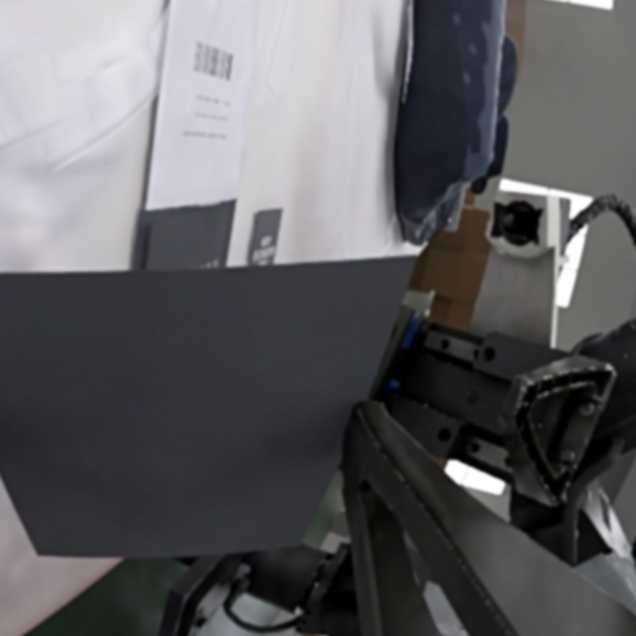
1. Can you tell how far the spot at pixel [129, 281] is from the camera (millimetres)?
73
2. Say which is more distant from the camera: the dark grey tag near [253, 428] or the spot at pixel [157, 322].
dark grey tag near [253, 428]
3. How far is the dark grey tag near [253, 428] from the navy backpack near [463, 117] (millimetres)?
537
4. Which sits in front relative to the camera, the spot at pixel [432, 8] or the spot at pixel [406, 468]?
spot at pixel [406, 468]
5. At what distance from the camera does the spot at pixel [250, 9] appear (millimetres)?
217
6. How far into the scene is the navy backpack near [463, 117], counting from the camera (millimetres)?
560
